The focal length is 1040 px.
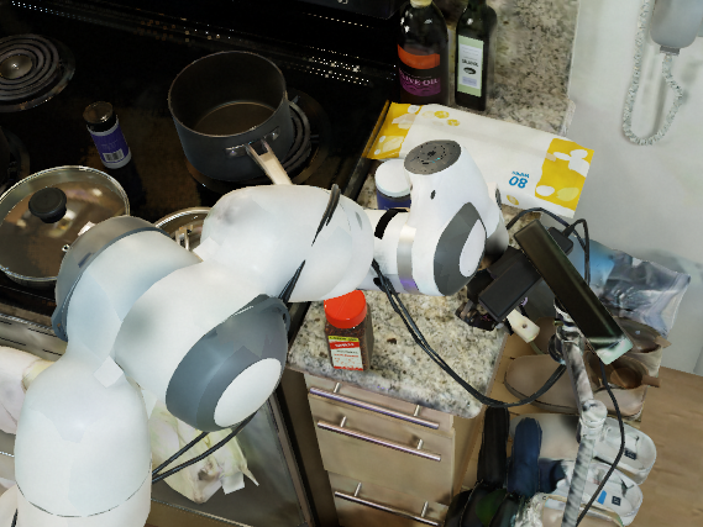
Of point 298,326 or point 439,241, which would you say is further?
point 298,326

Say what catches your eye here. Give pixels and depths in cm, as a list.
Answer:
- dark bottle (468,75): 167.2 cm
- black saucepan (209,98): 167.1 cm
- handset (687,10): 142.1 cm

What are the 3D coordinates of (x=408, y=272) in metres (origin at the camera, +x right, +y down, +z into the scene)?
(0.064, 0.009, 1.174)

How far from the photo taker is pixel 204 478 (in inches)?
65.35

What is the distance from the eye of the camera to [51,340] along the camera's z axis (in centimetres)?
157.1

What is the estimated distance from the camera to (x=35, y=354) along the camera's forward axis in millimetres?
1642

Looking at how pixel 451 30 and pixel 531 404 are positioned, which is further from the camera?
pixel 531 404

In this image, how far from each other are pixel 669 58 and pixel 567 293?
2.212ft

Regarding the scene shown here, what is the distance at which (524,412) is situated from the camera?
6.109 feet

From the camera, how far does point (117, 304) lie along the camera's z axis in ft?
2.829

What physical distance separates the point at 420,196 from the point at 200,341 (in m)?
0.422

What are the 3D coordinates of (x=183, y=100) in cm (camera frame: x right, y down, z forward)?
(-25.7, -25.2, 162.1)

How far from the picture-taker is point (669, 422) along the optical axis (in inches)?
90.79

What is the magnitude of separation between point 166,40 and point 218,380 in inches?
43.88

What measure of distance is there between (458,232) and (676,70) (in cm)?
66.9

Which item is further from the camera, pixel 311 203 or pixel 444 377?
pixel 444 377

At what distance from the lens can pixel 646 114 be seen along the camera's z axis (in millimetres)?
1727

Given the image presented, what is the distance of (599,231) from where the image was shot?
2.043 m
